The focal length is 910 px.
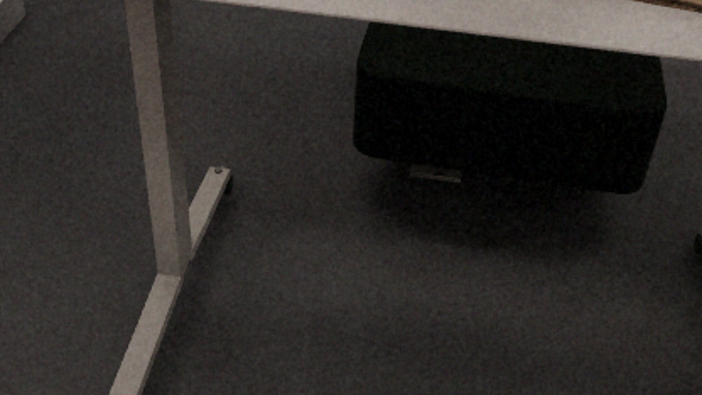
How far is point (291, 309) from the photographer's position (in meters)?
1.68

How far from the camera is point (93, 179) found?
6.337 ft

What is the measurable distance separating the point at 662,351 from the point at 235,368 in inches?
30.11

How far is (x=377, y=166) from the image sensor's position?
2.00 metres

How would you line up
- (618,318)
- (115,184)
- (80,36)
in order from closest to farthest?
(618,318) → (115,184) → (80,36)

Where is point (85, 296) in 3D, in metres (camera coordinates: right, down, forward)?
(-0.473, 0.175, 1.691)

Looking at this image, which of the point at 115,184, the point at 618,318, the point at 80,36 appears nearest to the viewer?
the point at 618,318

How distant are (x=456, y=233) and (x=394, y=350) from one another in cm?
33.3

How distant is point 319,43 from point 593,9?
4.804 ft

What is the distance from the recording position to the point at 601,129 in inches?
66.42

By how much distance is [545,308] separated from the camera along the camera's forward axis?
1.71 meters

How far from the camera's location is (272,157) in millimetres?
2011

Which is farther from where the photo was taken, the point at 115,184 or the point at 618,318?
the point at 115,184

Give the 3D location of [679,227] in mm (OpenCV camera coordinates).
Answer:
(701, 64, 1894)

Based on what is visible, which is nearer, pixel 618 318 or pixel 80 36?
pixel 618 318

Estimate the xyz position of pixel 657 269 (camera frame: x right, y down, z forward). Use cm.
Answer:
(61.7, 14.6, 179.6)

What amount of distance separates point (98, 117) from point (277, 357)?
0.80 m

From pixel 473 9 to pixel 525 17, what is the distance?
0.185 feet

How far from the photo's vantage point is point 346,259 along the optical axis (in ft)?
5.86

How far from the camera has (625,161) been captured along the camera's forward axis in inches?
67.86

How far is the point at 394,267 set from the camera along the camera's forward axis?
1.77 metres

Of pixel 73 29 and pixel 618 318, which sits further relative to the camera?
pixel 73 29

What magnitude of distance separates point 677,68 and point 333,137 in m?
0.99
